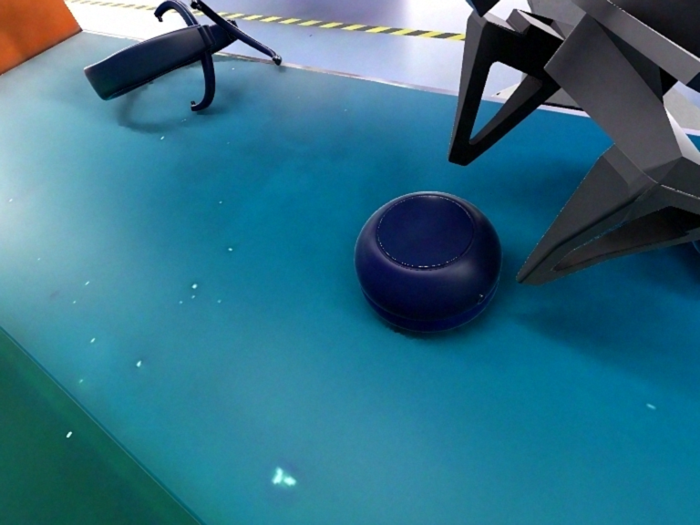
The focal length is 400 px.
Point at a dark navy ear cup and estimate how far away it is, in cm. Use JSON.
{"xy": [399, 254], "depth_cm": 20.2}
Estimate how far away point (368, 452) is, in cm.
19.2
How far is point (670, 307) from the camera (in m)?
0.207
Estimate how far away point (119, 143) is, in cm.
40.0
